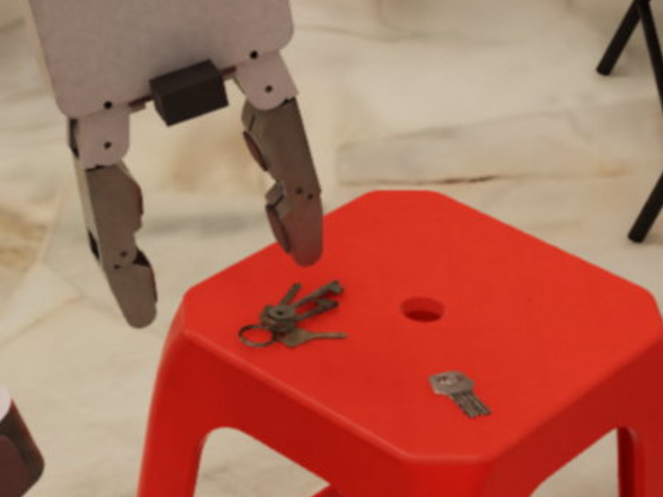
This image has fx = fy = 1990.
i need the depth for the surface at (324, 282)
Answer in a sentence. As far as I can tell, the surface at (324, 282) is 1.43 m from the camera.
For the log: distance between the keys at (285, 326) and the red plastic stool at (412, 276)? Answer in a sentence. Taking depth into account, the keys at (285, 326) and the red plastic stool at (412, 276) are 0.12 m apart.
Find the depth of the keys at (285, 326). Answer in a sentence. In this image, the depth of the keys at (285, 326) is roughly 1.37 m.
